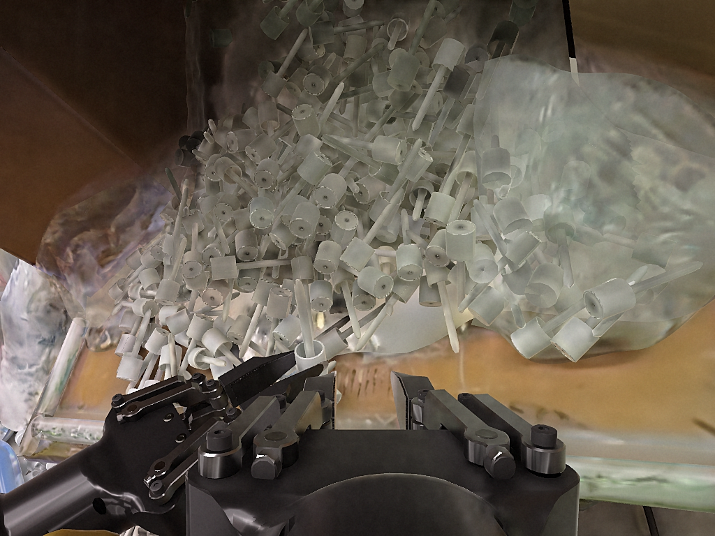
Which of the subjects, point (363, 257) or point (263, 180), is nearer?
point (363, 257)

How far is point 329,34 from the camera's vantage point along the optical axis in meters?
0.470

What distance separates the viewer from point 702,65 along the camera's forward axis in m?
0.314

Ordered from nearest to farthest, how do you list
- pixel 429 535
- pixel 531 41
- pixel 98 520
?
pixel 429 535 → pixel 98 520 → pixel 531 41

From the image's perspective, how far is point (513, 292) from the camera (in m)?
0.335

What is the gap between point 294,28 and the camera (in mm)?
537

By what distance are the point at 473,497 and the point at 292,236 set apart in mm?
344

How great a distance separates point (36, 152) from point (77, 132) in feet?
0.146

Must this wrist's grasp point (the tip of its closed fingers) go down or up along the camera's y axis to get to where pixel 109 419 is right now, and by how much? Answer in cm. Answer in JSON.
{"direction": "down", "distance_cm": 3.8}

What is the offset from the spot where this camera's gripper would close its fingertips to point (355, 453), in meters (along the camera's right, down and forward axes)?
(-0.004, -0.004, -0.107)

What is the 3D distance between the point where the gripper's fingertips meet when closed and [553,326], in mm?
150

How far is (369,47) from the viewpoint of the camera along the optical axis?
48.9cm

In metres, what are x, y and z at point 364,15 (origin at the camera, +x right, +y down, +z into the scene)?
(0.007, -0.251, 0.496)

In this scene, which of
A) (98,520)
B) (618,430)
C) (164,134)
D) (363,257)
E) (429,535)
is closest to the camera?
(429,535)

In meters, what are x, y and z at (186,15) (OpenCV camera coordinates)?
(-0.193, -0.285, 0.560)

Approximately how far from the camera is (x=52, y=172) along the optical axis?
536 millimetres

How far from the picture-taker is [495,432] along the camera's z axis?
0.124 m

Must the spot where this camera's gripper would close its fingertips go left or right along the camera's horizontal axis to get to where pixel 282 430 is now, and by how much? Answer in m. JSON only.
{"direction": "left", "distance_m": 0.022}

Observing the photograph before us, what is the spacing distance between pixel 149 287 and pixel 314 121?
0.270m

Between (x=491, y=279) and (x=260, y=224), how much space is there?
0.189m

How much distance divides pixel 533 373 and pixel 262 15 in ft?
1.561

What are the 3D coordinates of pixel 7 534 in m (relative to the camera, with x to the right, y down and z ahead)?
(-0.162, 0.124, 0.230)

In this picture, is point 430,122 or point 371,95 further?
point 371,95

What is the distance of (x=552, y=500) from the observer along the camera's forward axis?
0.108 meters

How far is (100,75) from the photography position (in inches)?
21.71

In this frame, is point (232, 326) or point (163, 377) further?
point (163, 377)

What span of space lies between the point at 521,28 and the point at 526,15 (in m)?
0.014
